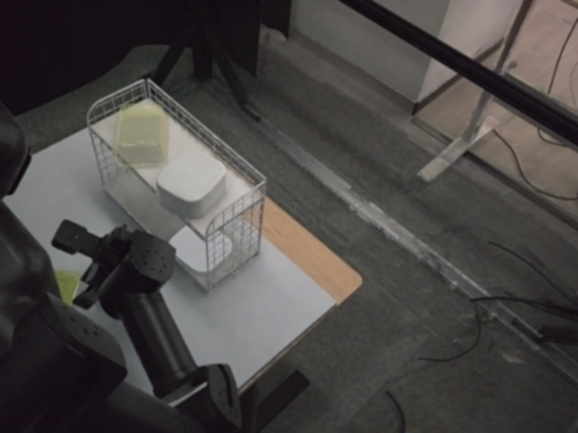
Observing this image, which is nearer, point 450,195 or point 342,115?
point 450,195

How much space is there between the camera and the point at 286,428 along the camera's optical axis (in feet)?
5.537

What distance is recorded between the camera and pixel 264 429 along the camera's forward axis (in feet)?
5.510

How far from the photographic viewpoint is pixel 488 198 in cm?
232.2

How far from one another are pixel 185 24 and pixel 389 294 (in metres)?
1.347

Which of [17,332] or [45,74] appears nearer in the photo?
[17,332]

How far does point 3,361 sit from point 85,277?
63.4 centimetres

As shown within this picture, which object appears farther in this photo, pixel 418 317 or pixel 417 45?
pixel 418 317

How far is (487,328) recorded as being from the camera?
1948 millimetres

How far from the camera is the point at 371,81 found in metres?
2.676

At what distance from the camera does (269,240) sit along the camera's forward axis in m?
1.347

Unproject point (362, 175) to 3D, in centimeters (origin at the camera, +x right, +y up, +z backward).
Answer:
(30.3, 16.9, -234.9)

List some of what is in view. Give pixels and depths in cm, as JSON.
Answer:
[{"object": "translucent food container", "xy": [152, 139], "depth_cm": 114.8}, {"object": "white food container", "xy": [194, 192], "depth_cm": 106.2}]

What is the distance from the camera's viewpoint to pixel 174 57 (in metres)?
2.389

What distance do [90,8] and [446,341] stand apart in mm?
1712

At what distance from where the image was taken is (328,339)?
6.156 ft

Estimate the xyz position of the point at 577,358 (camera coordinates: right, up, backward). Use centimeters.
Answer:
(96.3, -47.4, -190.4)

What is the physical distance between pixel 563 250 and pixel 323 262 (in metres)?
1.299
